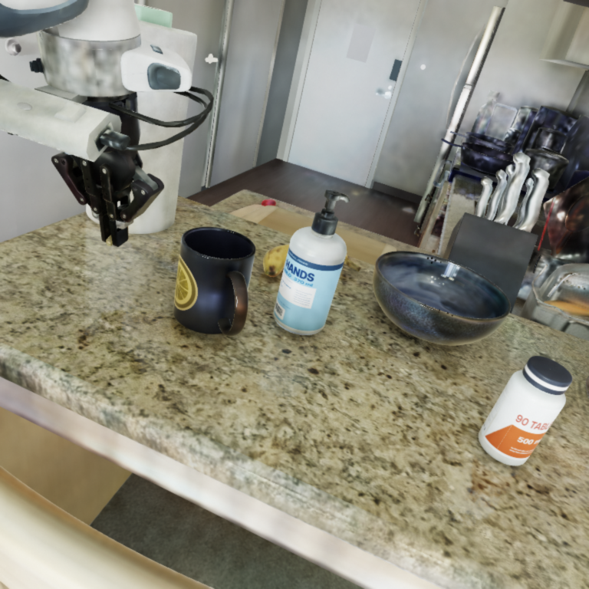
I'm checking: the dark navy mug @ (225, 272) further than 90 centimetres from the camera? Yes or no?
no
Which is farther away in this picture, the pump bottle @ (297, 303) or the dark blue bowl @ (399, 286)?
the dark blue bowl
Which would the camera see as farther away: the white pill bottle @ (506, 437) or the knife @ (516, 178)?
the knife
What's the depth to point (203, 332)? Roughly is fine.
54 centimetres
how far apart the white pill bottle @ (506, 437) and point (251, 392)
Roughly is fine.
25 centimetres
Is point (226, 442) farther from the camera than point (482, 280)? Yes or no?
no
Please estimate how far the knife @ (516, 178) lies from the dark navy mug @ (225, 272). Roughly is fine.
61 centimetres
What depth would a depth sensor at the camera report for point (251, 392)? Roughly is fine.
48 centimetres
